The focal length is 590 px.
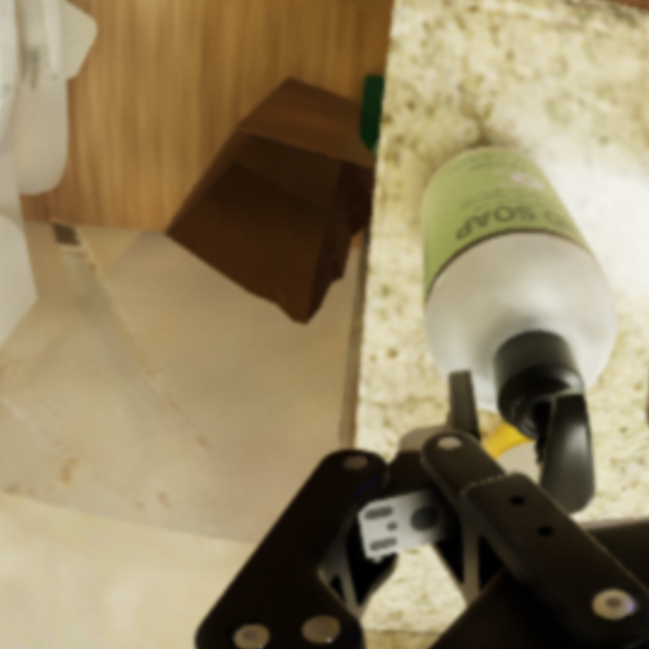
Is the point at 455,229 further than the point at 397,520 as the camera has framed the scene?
Yes

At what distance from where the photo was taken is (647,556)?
0.076 m

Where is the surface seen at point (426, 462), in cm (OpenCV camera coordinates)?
(2.0, 2.8, 11.4)

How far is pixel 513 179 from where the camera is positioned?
8.51 inches

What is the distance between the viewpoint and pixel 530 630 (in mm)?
68

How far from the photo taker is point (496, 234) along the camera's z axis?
179mm

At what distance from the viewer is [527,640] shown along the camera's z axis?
0.067 m

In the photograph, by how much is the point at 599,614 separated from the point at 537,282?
11.7cm

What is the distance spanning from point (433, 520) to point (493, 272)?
8.2cm

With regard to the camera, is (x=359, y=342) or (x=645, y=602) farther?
(x=359, y=342)

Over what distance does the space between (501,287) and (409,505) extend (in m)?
0.079

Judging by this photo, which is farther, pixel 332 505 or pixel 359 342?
pixel 359 342

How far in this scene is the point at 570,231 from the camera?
0.183 metres

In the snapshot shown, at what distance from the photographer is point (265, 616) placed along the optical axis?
0.251ft

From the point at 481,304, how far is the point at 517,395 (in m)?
0.030

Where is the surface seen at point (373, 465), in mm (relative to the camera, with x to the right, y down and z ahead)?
(9, 28, 112)

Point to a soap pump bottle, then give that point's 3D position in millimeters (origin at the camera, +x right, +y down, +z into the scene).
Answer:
[484,280], at (47, -13, 169)

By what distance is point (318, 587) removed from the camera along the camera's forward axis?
0.081 m
